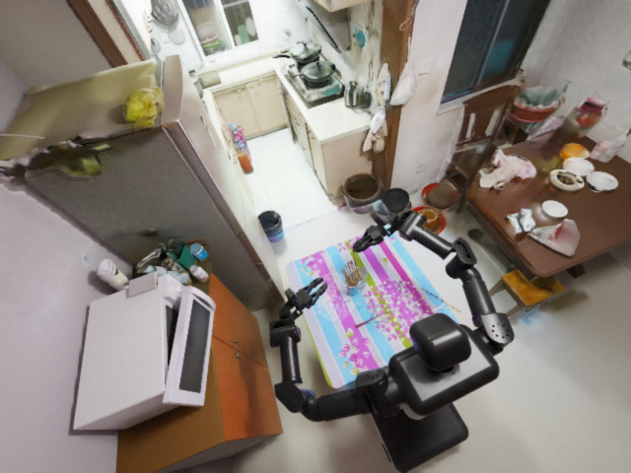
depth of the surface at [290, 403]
3.3 feet
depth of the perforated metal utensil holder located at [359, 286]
5.1 feet
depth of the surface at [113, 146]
3.1 feet
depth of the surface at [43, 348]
2.9 feet
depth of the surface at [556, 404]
5.9 feet
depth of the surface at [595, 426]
5.6 feet
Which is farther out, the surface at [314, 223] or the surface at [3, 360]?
the surface at [314, 223]
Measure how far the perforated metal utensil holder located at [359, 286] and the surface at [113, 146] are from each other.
4.2 feet
